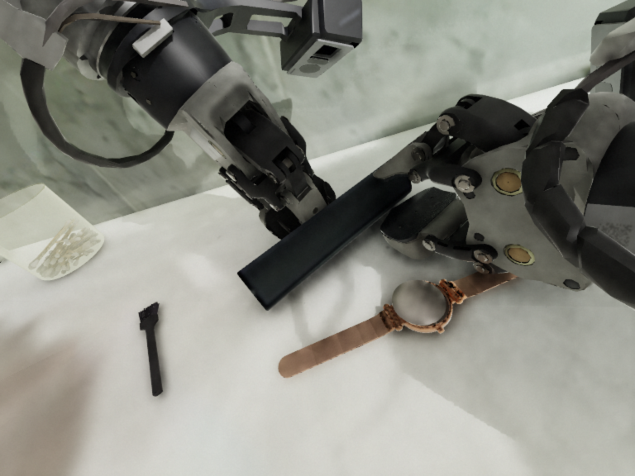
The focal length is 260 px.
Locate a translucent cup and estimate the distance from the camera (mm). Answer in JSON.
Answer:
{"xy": [68, 237], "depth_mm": 273}

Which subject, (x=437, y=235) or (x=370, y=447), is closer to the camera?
(x=370, y=447)

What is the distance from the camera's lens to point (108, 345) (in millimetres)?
199

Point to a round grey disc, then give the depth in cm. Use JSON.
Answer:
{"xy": [428, 300], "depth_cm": 14.9}

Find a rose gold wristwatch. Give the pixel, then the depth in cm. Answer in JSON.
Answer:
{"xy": [458, 294], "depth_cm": 15.0}

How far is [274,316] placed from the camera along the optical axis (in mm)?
180

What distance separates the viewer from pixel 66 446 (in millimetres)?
153

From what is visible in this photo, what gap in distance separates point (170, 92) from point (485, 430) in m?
0.214

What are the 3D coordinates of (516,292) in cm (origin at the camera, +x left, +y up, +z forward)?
(-11.6, -3.2, 15.0)

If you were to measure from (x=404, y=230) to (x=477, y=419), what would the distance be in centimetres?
10.7

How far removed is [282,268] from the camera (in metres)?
0.166

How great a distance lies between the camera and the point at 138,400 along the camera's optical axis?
0.530 ft

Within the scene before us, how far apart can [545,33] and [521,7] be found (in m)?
0.046

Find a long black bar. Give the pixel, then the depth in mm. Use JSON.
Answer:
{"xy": [359, 204], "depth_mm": 187}

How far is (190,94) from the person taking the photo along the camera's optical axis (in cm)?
12.9

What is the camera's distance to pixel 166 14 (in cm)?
11.5

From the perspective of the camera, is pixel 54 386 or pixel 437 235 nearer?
pixel 437 235

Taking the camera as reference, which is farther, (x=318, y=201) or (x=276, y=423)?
(x=318, y=201)

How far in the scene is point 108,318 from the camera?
0.720 ft

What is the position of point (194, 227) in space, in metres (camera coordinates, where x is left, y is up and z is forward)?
(0.136, 0.011, 0.285)

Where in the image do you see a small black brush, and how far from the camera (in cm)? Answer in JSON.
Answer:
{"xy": [146, 321], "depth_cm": 19.8}

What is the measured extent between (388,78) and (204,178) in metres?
0.253
